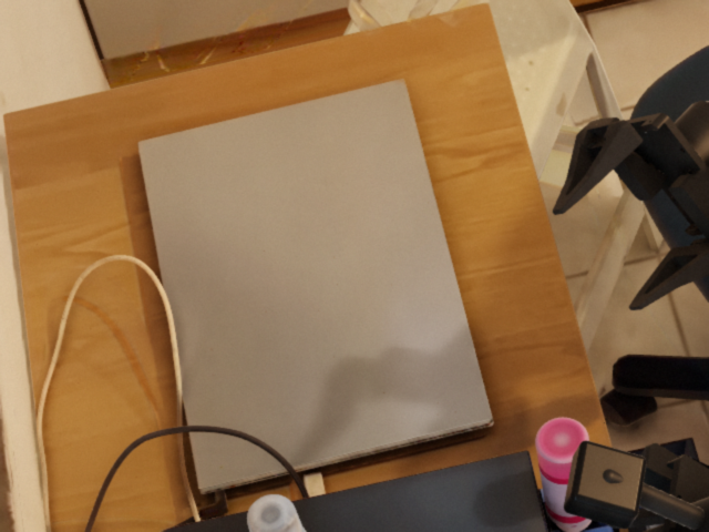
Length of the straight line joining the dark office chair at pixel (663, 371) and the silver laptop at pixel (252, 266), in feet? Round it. Roughly 3 feet.
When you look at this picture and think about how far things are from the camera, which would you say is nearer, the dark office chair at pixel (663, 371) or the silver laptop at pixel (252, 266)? The silver laptop.
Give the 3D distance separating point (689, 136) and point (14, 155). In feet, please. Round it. Roughly 2 feet.
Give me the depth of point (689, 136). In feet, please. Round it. Roughly 6 feet.
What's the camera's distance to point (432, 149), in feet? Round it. Roughly 7 feet.
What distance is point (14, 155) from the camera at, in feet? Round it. Roughly 7 feet.
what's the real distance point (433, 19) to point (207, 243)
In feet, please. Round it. Roughly 1 foot.
